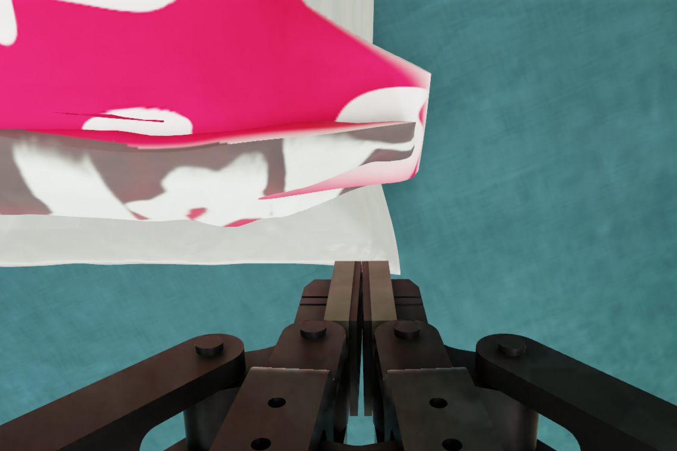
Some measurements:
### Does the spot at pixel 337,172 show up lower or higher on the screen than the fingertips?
higher

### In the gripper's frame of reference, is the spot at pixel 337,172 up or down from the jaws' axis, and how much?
up by 24 millimeters

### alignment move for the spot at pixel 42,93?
left by 86 millimeters, up by 49 millimeters

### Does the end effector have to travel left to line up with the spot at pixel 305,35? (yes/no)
yes

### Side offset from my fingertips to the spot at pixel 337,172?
left by 8 millimeters

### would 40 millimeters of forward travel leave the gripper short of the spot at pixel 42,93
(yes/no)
no

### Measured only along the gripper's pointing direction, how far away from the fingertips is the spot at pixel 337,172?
44 millimeters

